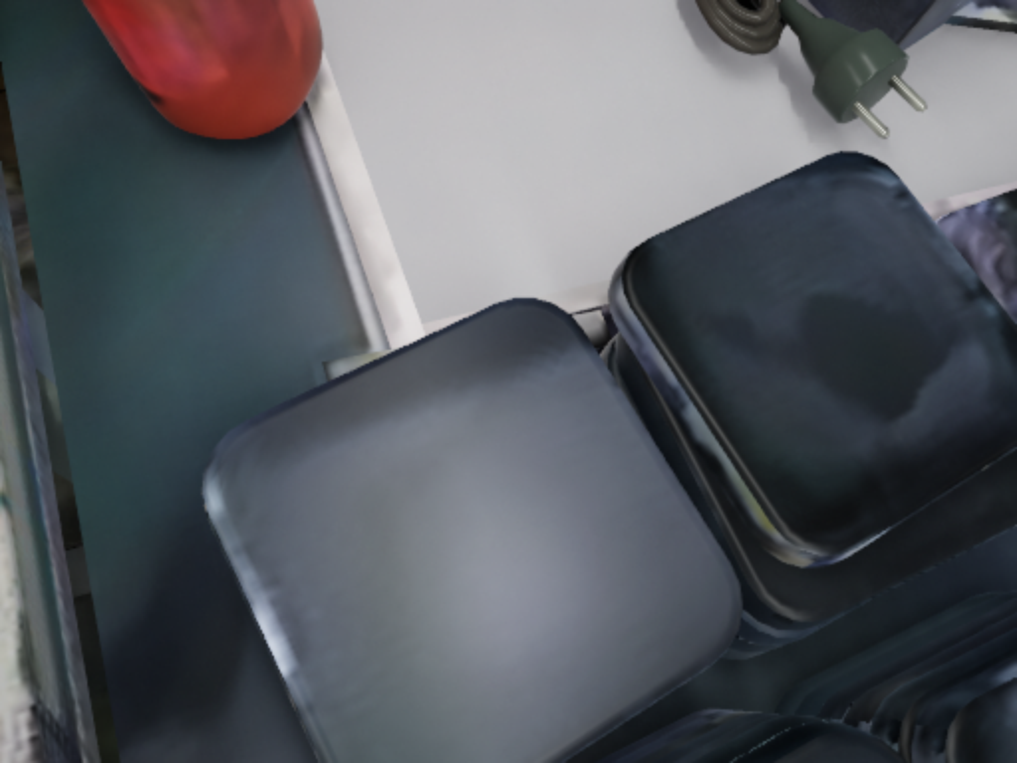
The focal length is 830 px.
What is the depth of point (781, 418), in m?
0.255
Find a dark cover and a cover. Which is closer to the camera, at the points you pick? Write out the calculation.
Dark cover: at (813, 297), depth ≈ 27.2 cm
Cover: at (434, 539), depth ≈ 21.8 cm
Comparison: 21.8 < 27.2
Closer to the camera: cover
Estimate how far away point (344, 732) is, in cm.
19.9
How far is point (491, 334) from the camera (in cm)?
24.0
